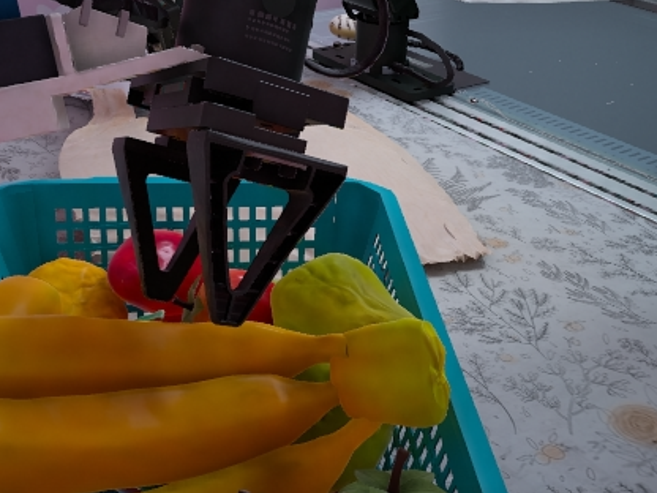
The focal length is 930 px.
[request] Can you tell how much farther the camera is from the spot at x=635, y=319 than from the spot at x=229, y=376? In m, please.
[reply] 0.267 meters
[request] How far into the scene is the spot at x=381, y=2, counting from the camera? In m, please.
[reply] 0.422 meters
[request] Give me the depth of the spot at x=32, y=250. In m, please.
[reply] 0.588 meters
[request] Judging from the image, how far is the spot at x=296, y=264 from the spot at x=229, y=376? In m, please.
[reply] 0.213 meters
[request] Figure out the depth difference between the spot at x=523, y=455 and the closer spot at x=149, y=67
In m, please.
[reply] 0.167 meters
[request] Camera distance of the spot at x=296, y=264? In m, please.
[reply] 0.609 meters
